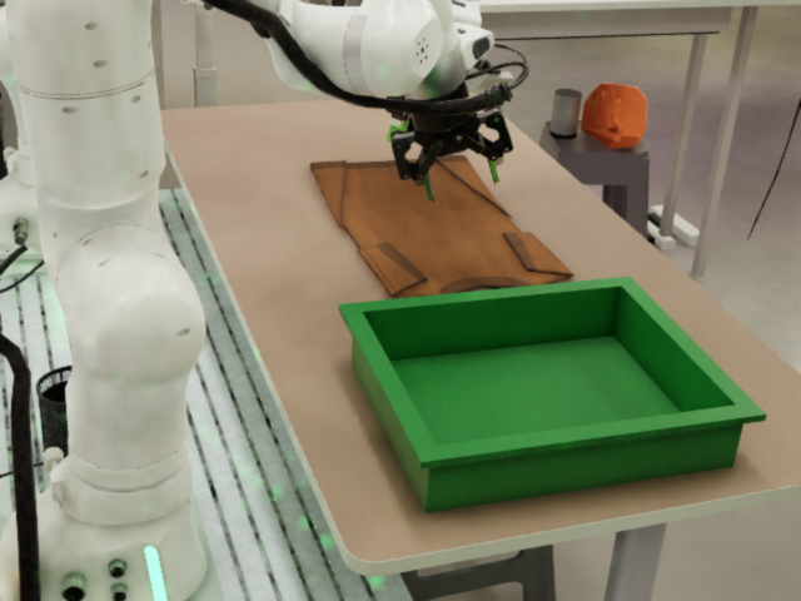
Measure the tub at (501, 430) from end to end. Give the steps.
Real size: about 36.6 cm
Opposite edges: (374, 410), (712, 359)
Size in pixels = sqrt((712 - 374)^2 + (410 - 359)^2) = 342 px
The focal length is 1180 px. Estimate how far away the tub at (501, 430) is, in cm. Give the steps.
Depth = focal length * real size / size in pixels = 1180 * 36.6 / 342 = 126.3 cm
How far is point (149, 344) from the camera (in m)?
0.953
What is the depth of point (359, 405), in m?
1.288
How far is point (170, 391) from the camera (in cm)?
103.1
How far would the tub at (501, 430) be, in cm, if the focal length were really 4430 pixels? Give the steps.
Depth = focal length * real size / size in pixels = 4430 * 36.6 / 342 = 474.1 cm
